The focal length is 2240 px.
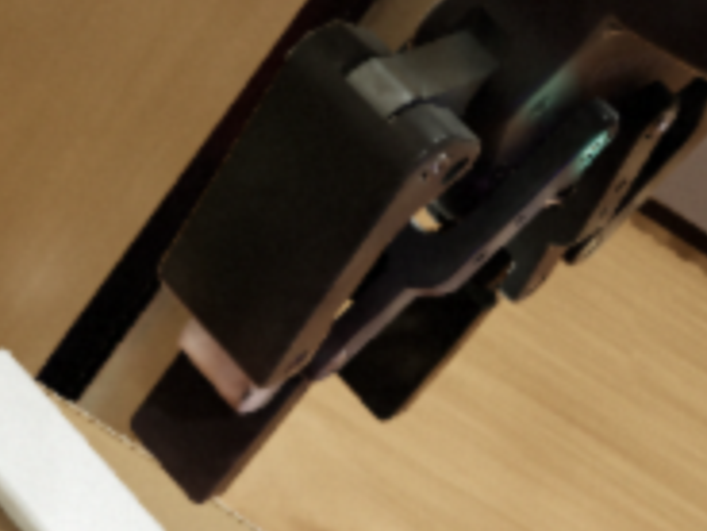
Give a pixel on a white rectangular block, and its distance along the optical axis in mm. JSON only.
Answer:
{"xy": [51, 475], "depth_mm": 485}

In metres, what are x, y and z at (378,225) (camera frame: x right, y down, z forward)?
(0.004, -0.006, 0.340)

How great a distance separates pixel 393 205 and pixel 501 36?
0.04 m

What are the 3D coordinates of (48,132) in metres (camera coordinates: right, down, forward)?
(-0.135, -0.059, 0.985)

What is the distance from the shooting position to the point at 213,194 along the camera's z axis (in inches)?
14.04

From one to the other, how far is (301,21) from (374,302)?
1.931 feet

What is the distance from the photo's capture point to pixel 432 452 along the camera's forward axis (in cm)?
189.6

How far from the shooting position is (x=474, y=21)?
0.36m

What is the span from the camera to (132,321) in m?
1.06

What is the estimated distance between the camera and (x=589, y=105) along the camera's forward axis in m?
0.38

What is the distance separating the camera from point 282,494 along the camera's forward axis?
5.685 feet

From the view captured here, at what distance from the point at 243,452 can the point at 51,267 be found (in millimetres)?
632

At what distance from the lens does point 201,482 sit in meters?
0.41

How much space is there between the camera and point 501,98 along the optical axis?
1.163 feet
